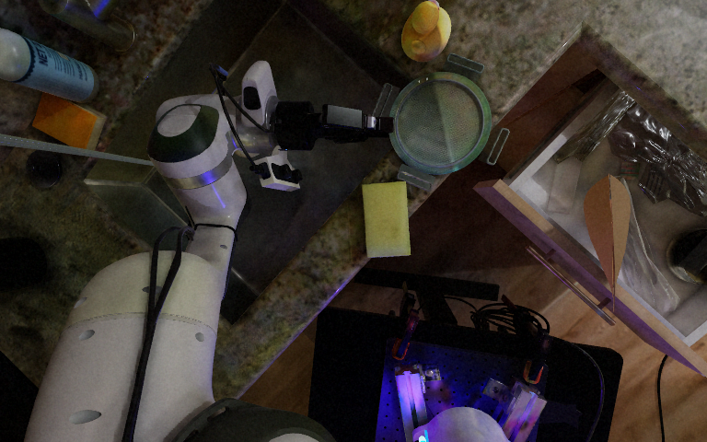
I need the width of the yellow sponge seen at (x=382, y=229).
about 6.6 centimetres
checking depth order, the dark round disc or the soap bottle seen at (x=35, y=67) nearer the camera?
the soap bottle
Whats the length of the yellow sponge seen at (x=382, y=229)
about 11.3 centimetres
What is the depth value of the open drawer seen at (x=525, y=213)?
about 48.5 centimetres
